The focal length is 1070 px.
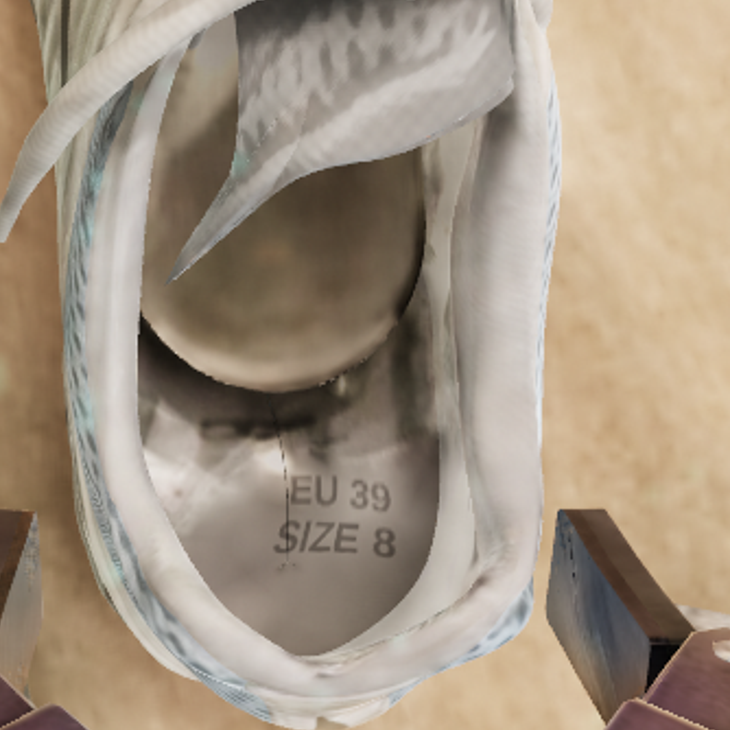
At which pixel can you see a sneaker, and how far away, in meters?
(276, 543), 0.220 meters

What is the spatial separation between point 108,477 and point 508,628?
63 millimetres

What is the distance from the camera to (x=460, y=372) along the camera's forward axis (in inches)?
6.94

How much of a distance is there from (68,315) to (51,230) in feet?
0.254

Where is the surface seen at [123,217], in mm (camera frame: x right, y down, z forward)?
(-35, -22, 152)

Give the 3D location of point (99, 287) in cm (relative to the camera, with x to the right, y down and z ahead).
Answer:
(-4.0, -1.2, 15.7)

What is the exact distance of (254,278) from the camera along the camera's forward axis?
208 mm

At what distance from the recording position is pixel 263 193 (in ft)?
0.465

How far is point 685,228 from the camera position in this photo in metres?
0.259

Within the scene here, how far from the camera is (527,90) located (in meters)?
0.146

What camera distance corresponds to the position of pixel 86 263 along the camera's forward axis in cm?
15.7

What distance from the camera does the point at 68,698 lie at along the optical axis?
23.4 cm

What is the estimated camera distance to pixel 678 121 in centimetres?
26.0
